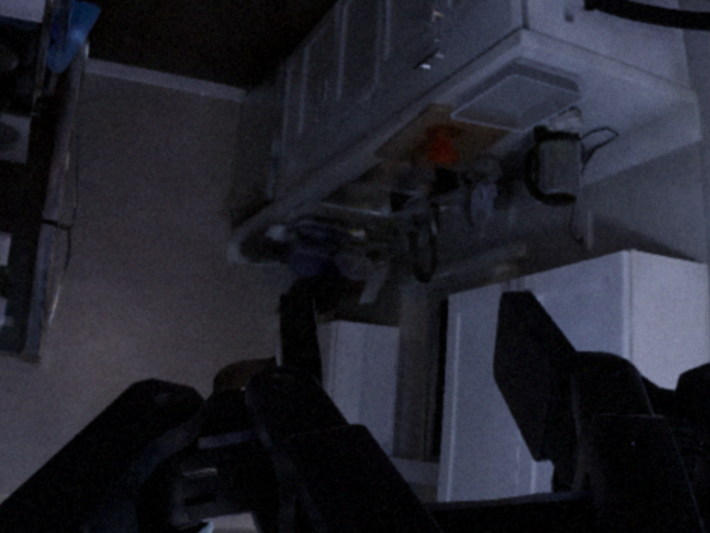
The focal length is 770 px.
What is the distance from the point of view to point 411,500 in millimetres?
85

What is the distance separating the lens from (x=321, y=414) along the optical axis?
110mm

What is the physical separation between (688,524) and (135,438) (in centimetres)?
7.3

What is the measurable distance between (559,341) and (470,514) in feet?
0.182

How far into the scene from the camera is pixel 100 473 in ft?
0.306

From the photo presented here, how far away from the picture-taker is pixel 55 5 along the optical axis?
5.896 ft

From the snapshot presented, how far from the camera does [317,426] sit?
4.21 inches

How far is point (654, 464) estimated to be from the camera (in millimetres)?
92

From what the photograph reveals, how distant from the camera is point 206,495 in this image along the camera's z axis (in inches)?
4.54

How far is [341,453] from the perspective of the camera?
9.4 cm

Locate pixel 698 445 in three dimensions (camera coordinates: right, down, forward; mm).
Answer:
(58, 31, 119)

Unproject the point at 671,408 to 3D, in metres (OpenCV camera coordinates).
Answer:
(0.055, 0.025, 0.124)

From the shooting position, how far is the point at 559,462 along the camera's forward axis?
13.3 centimetres

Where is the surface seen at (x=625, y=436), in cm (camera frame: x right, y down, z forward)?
(3.7, 2.3, 9.9)
